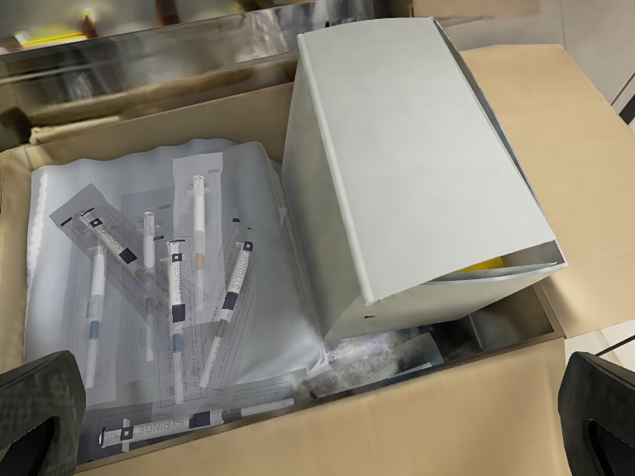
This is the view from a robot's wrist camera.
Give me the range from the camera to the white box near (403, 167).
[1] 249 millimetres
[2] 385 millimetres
1
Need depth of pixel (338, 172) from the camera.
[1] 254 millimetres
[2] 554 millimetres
1
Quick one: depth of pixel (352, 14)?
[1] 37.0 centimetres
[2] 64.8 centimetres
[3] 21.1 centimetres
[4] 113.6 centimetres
1
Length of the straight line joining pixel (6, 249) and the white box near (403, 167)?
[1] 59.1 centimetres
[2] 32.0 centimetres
2
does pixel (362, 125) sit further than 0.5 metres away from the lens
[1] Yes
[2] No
2
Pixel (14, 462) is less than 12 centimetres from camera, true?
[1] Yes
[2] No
1
